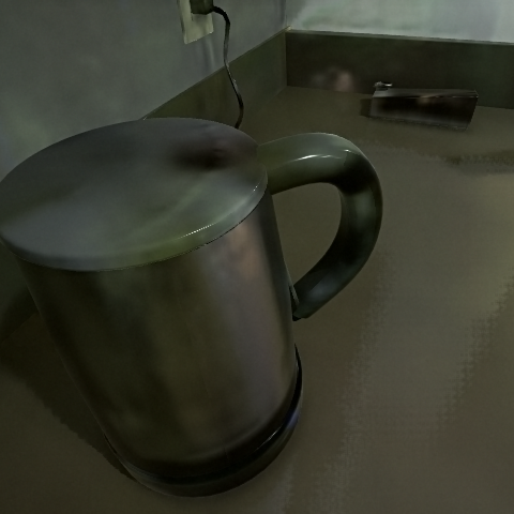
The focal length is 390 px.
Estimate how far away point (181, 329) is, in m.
0.162
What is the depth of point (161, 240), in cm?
13.8
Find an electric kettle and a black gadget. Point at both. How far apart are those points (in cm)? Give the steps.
Electric kettle: at (126, 255), depth ≈ 13.5 cm
Black gadget: at (399, 107), depth ≈ 67.2 cm
Gap across the image ≈ 35.3 cm
Depth gap = 67.2 - 13.5 = 53.7 cm
Distance = √(gap across the image² + depth gap²) = √(35.3² + 53.7²) = 64.3 cm
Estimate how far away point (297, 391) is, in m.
0.276
